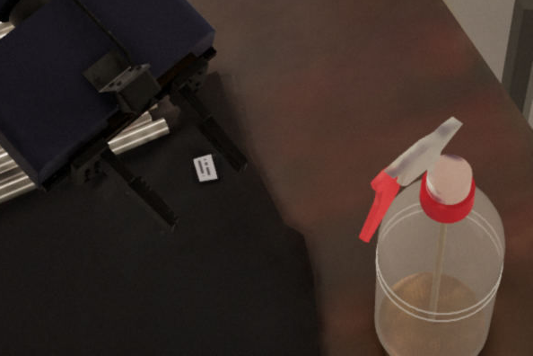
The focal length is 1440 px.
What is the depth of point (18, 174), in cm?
120.1
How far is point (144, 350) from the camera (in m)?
1.117
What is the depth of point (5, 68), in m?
0.907
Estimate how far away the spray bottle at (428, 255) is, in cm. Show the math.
True size ≈ 8.5 cm
Opposite edges: (376, 254), (504, 257)
Size in pixels = √((504 - 376)² + (257 - 254)²) = 128 px
Distance from the camera = focal length · true size / size in pixels = 1440 · 8.5 / 128 = 95.6 cm
